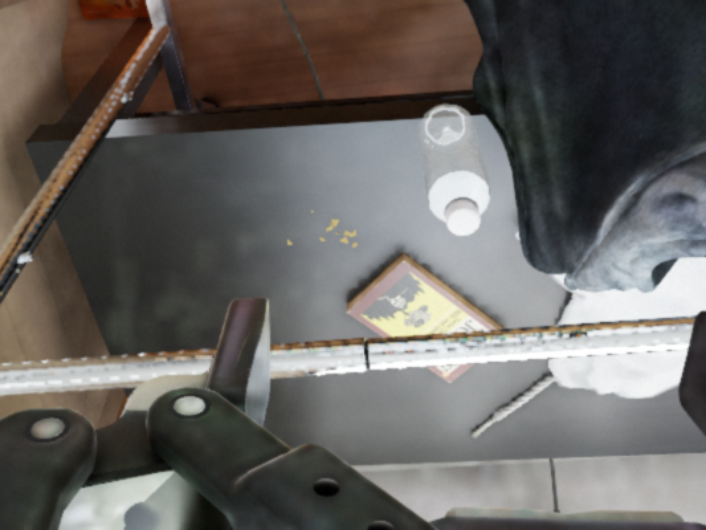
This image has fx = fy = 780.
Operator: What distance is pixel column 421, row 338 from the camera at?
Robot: Along the camera's viewing axis, pixel column 421, row 338 is 50.2 cm out.
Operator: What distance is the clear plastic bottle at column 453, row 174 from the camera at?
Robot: Along the camera's viewing axis, the clear plastic bottle at column 453, row 174 is 71.8 cm out.
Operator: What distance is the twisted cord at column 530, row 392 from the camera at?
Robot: Along the camera's viewing axis, the twisted cord at column 530, row 392 is 107.7 cm out.
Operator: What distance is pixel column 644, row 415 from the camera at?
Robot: Along the camera's viewing axis, pixel column 644, row 415 is 111.0 cm out.
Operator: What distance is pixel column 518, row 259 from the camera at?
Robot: Along the camera's viewing axis, pixel column 518, row 259 is 96.1 cm out.
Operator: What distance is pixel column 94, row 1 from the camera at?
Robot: Along the camera's viewing axis, pixel column 94, row 1 is 121.4 cm out.
